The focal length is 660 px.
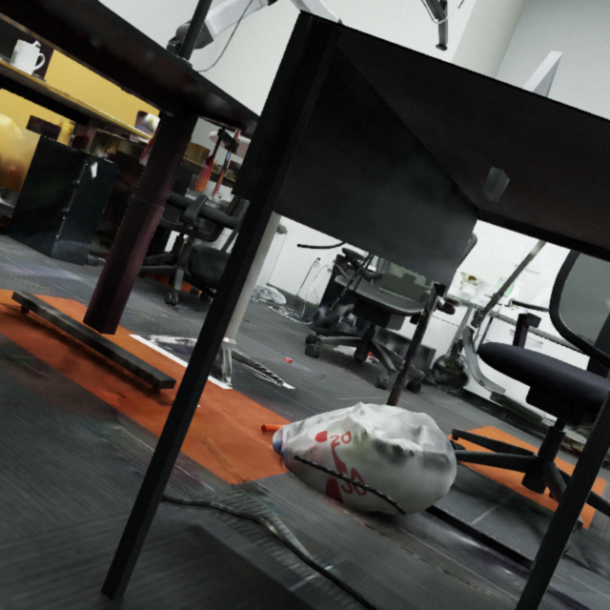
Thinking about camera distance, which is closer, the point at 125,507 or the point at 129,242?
the point at 125,507

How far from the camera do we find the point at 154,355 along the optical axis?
6.855 ft

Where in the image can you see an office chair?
[585, 274]

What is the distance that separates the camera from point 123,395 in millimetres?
1586

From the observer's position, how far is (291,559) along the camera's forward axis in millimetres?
1101

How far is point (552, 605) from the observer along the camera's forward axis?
135.8 centimetres

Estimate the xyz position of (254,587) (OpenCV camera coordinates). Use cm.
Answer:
(-7.4, 41.7, 97.1)

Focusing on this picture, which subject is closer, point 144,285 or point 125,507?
point 125,507

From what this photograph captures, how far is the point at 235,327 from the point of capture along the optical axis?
90.26 inches

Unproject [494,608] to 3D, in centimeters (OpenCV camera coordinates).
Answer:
(35.4, 56.8, 123.1)

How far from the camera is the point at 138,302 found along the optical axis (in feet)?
9.482

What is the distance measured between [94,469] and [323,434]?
56.1cm

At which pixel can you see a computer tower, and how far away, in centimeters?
(66,174), 312.0 centimeters

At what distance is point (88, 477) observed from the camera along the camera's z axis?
110.3 centimetres

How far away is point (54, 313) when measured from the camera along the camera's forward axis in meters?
1.864

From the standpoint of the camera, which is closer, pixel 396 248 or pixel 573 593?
pixel 396 248

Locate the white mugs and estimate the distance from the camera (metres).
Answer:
(30,52), 2.744 metres

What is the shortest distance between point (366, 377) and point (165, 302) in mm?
1076

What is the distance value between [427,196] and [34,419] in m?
0.865

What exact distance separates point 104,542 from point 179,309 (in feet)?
7.432
